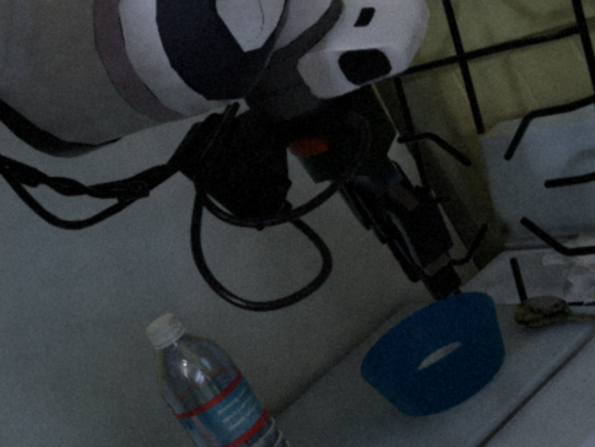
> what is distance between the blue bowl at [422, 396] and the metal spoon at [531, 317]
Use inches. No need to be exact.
5 inches.
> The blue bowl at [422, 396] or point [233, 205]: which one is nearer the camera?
Point [233, 205].
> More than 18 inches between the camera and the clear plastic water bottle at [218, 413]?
Yes.
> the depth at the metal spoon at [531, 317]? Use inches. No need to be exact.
43 inches.
